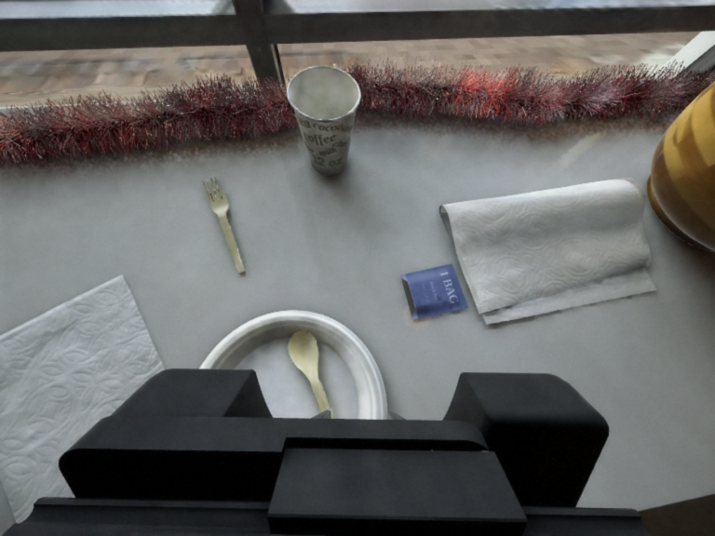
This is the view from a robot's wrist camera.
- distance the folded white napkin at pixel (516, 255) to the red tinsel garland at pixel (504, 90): 29 cm
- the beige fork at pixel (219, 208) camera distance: 37 cm
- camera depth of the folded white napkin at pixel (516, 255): 37 cm
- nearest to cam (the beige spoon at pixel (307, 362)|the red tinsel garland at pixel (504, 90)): the beige spoon
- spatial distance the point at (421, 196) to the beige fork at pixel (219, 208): 30 cm
